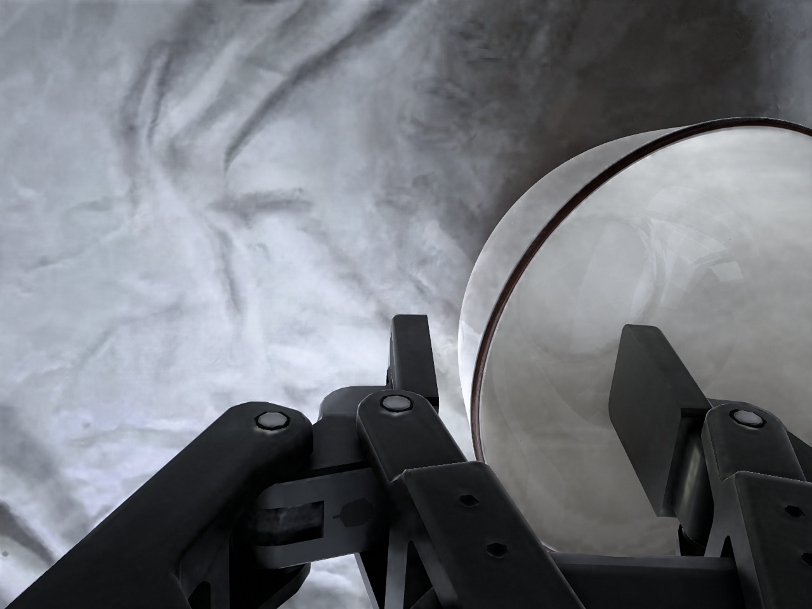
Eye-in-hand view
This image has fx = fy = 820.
### With 57 mm more along my pointing direction, would I still be short of point (16,340)?
No

### With 70 mm more along my pointing direction, would I still be short of point (130,25)?
No

### With 28 mm more along my pointing direction, would I still be short of point (448,181)?
Yes

